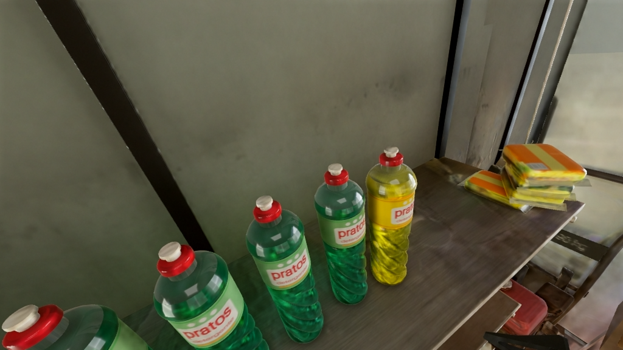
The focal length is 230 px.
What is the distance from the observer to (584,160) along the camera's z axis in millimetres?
910

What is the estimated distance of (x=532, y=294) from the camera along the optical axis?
998 mm

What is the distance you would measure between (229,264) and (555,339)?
50.2 cm

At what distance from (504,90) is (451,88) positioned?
338mm

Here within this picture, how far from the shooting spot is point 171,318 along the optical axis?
185 millimetres

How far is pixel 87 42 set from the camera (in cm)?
24.8

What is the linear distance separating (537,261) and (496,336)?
1344 mm

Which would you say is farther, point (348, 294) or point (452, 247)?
point (452, 247)

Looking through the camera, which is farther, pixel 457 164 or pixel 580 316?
pixel 580 316

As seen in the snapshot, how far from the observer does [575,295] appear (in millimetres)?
1042

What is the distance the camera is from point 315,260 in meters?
0.445

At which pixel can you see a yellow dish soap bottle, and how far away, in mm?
(383, 220), 304 mm

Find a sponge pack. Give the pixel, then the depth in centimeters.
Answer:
(546, 161), 42.0 centimeters

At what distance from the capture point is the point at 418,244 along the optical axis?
438mm

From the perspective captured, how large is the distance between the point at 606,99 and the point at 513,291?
2.727 feet

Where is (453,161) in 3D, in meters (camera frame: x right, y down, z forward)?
(0.412, -0.038, 0.659)

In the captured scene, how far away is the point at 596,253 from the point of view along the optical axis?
931 millimetres

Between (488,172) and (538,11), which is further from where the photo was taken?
(538,11)

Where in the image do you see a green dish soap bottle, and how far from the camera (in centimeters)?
(205,291), 19.2 centimeters

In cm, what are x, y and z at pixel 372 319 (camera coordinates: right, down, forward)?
(9.1, 21.6, 33.9)
